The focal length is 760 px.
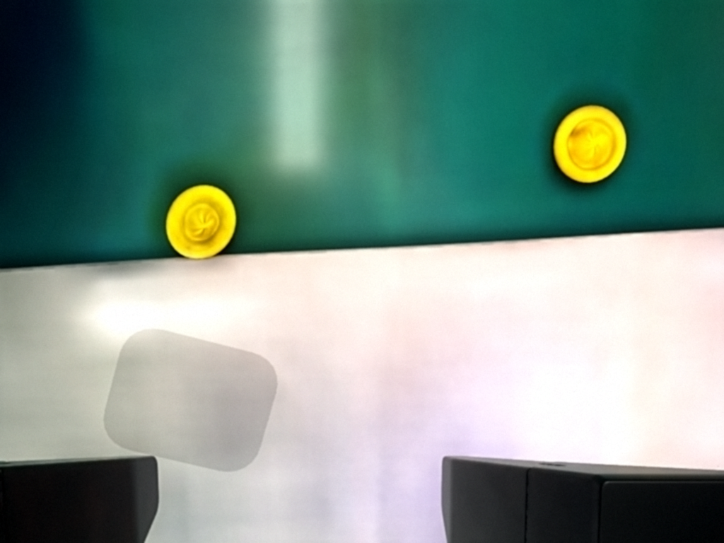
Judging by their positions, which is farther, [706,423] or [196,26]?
[706,423]

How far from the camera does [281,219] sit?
0.211m

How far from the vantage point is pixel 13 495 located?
3.70 inches

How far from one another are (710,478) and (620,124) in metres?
0.159

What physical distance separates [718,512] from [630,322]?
15.8 cm

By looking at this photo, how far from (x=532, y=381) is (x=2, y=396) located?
149 millimetres

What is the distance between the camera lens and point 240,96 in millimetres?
205

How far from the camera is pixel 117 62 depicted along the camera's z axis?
20.0 centimetres

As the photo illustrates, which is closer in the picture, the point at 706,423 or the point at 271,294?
the point at 271,294

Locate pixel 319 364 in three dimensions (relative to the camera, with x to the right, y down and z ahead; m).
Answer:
(-0.012, 0.026, 0.215)

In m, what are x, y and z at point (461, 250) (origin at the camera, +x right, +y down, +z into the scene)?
(0.028, -0.006, 0.213)

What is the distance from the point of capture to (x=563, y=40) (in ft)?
0.695

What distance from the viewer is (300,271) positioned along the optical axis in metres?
0.210

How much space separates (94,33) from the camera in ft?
0.650

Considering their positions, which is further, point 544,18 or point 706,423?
point 706,423

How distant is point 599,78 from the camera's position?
0.705 ft

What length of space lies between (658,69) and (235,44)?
0.119m
